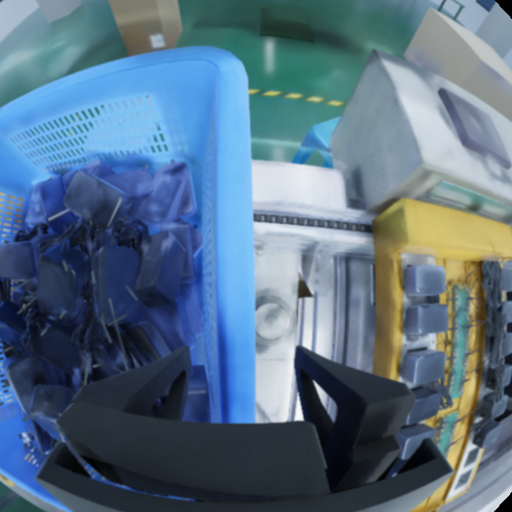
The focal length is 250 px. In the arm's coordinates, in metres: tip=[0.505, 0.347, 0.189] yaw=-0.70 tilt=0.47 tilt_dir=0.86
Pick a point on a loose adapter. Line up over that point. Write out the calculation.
Loose adapter: at (23, 261)
Going straight down, the gripper lands at: (239, 326)
Error right in the picture ≈ -0.212 m
Error up in the picture ≈ 0.061 m
Picture right, in the arm's axes = (cos(yaw), sin(yaw)) = (cos(-0.70), sin(-0.70)) = (0.765, -0.644)
Picture up, in the arm's axes = (-sin(yaw), cos(yaw)) = (0.644, 0.765)
Move = error right · picture right + error up · picture up = -0.212 · (0.765, -0.644) + 0.061 · (0.644, 0.765) = (-0.123, 0.183) m
New position = tip + move = (0.505, 0.347) + (-0.123, 0.183) = (0.382, 0.530) m
Distance to move = √((-0.123)² + 0.183²) = 0.220 m
Lined up before the move (within 0.02 m)? 0.220 ≥ 0.02, so no
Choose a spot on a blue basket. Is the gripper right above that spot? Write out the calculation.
Blue basket: at (132, 212)
Going straight down, the gripper lands at: (239, 326)
Error right in the picture ≈ -0.109 m
Error up in the picture ≈ 0.120 m
Picture right, in the arm's axes = (cos(yaw), sin(yaw)) = (cos(-0.70), sin(-0.70)) = (0.765, -0.644)
Picture up, in the arm's axes = (-sin(yaw), cos(yaw)) = (0.644, 0.765)
Move = error right · picture right + error up · picture up = -0.109 · (0.765, -0.644) + 0.120 · (0.644, 0.765) = (-0.006, 0.162) m
New position = tip + move = (0.505, 0.347) + (-0.006, 0.162) = (0.499, 0.509) m
Distance to move = √((-0.006)² + 0.162²) = 0.162 m
Lined up (within 0.02 m)? 0.162 ≥ 0.02, so no
